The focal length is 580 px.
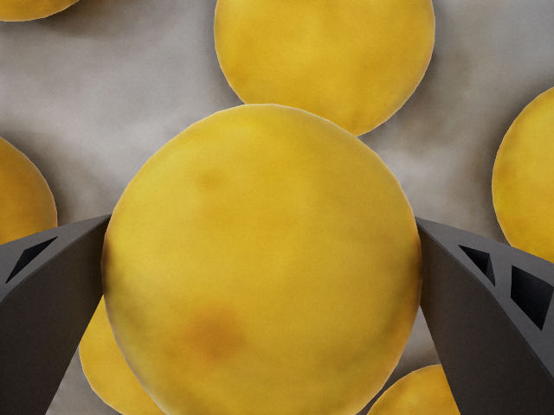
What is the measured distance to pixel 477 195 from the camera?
0.216 m

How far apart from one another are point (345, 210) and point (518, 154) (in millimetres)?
109

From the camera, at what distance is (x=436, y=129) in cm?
21.5

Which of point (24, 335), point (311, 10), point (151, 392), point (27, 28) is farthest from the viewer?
point (27, 28)

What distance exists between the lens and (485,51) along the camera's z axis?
0.698 ft

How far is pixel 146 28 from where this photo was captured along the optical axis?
0.703ft

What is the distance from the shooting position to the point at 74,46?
215mm

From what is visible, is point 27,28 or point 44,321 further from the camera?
point 27,28

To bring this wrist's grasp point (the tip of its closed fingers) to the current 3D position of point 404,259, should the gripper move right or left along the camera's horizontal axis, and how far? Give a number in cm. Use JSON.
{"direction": "right", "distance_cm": 2.8}

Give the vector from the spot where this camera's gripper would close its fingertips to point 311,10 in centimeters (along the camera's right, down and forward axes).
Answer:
(1.4, -7.0, 3.9)

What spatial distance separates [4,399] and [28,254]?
0.093 ft

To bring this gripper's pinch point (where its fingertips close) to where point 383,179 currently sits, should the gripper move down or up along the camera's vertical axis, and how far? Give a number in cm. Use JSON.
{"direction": "up", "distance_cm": 1.7}

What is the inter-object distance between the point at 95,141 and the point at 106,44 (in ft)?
0.119

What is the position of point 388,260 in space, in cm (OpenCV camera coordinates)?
(2.0, 1.0, 10.5)

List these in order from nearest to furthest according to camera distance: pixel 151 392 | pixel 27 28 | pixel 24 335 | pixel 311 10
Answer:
pixel 24 335
pixel 151 392
pixel 311 10
pixel 27 28

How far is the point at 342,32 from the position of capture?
169 mm

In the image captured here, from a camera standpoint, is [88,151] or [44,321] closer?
[44,321]

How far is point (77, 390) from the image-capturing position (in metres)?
0.222

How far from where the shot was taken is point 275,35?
6.82 inches

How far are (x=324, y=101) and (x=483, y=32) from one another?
0.253ft

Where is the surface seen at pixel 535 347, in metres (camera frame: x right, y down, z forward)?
(0.034, 0.018, 0.076)

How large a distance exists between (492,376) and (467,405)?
1.3 cm

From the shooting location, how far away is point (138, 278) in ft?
0.340

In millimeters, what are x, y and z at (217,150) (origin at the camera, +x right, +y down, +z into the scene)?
(-11, -11, 107)

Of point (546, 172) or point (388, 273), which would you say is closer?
point (388, 273)

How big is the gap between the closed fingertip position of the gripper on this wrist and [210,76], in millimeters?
106

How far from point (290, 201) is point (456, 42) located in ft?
0.463
